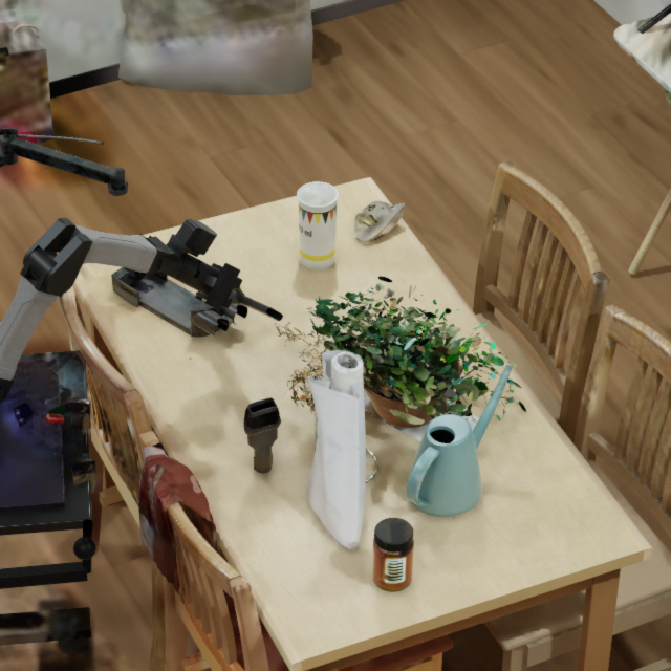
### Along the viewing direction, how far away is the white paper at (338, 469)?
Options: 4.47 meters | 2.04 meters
4.47 meters

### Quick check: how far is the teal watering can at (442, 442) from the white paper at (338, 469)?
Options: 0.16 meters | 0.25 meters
0.25 meters

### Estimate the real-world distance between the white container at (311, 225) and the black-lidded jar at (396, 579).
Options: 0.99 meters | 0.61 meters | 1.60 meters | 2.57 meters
0.99 meters

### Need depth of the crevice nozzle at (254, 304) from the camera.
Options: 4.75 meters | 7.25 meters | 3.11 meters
4.75 meters

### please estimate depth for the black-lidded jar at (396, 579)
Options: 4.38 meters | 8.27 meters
4.38 meters

